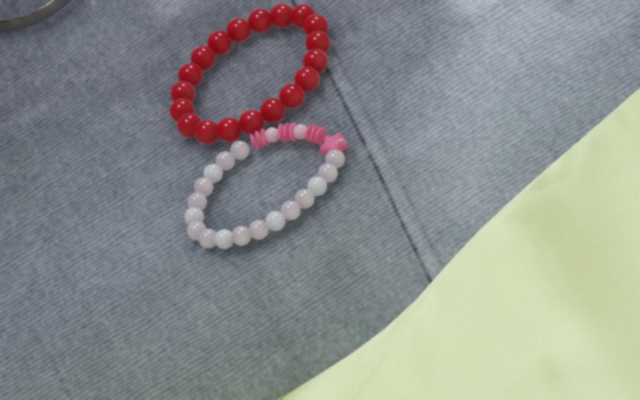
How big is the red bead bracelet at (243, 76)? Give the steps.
True size ≈ 6.8 cm
Endpoints: (171, 116), (326, 32)
Size in pixels = √((326 − 171)² + (116 − 32)²) = 176 px
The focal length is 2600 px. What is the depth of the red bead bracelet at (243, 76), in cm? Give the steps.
Depth = focal length × true size ÷ size in pixels = 2600 × 6.8 ÷ 176 = 100.5 cm
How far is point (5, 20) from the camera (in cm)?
106.3
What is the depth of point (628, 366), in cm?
75.2
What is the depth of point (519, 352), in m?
0.779
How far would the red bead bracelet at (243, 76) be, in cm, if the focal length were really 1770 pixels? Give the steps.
Depth = focal length × true size ÷ size in pixels = 1770 × 6.8 ÷ 176 = 68.4 cm
